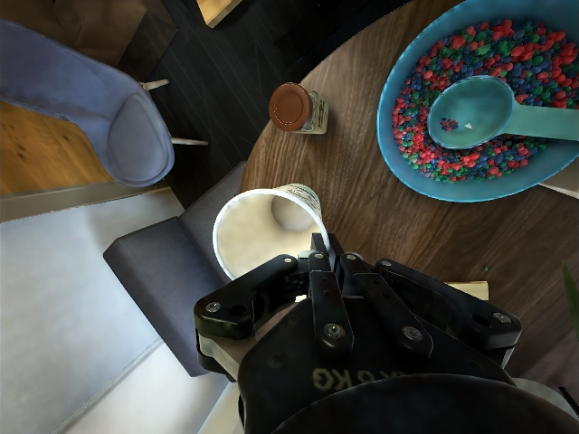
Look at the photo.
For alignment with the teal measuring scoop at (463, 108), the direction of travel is right.
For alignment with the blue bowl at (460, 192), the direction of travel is right.
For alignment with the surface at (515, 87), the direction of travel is right.
